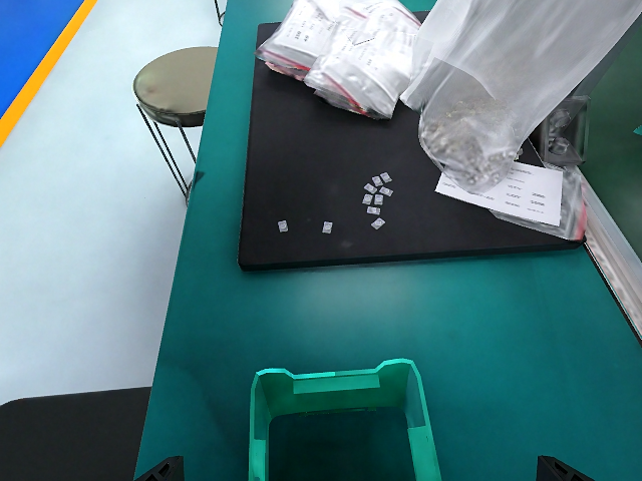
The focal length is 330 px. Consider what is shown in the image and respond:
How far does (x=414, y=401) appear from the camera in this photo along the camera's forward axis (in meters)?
0.158

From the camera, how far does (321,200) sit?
25.7cm

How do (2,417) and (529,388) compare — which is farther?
(2,417)

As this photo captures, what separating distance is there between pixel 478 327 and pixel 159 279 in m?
1.058

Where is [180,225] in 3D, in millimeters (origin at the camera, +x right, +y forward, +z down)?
(-504, 1173, -52)

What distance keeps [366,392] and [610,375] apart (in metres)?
0.149

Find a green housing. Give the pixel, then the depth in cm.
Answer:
(360, 385), 16.0 cm

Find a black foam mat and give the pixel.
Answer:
(310, 137)

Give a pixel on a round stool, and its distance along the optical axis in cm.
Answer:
(171, 102), 79.7 cm

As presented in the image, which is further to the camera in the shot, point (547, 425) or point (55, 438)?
point (55, 438)

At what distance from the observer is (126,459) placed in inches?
21.04

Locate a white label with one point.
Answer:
[531, 193]

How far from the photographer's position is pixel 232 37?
415 millimetres

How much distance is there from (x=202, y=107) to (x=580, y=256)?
795mm

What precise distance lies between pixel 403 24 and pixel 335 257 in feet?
0.857

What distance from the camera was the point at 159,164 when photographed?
1.335 meters

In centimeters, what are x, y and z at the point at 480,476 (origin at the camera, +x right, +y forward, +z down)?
(8.3, 16.9, 12.2)

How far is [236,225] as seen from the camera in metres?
0.259

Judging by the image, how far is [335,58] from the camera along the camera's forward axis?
11.68 inches

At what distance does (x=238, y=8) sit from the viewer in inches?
18.00

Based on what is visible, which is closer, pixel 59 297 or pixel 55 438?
pixel 55 438
